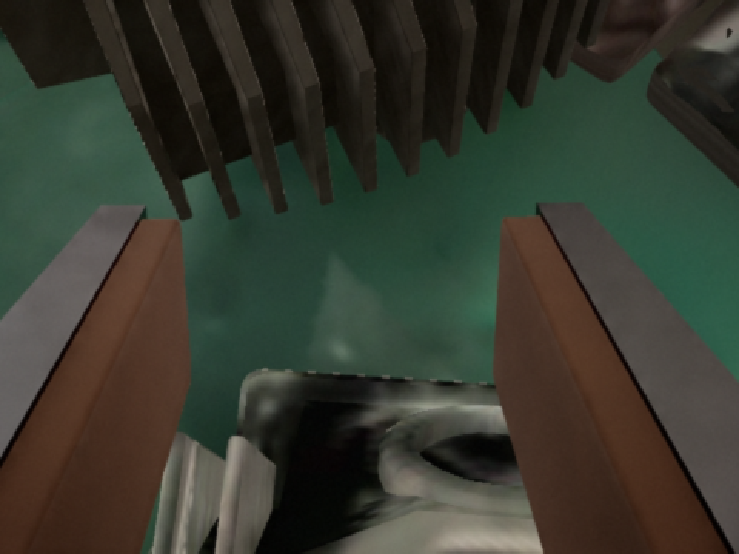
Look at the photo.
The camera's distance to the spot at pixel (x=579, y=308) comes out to 6.4 centimetres.
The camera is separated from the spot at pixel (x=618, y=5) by 25.1 centimetres.
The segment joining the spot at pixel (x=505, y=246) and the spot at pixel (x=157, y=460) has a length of 3.1 centimetres.
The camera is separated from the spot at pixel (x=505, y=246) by 7.9 centimetres.
